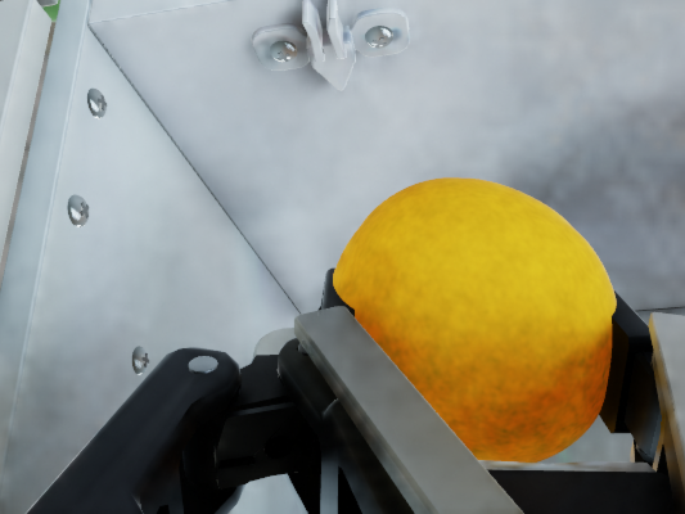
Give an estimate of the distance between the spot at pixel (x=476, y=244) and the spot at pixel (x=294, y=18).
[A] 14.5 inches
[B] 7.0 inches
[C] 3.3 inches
C
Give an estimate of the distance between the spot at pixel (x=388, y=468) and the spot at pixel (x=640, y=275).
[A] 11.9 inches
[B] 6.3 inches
A
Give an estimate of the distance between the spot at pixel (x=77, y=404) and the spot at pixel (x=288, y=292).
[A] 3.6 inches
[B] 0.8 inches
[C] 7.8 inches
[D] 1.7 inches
C
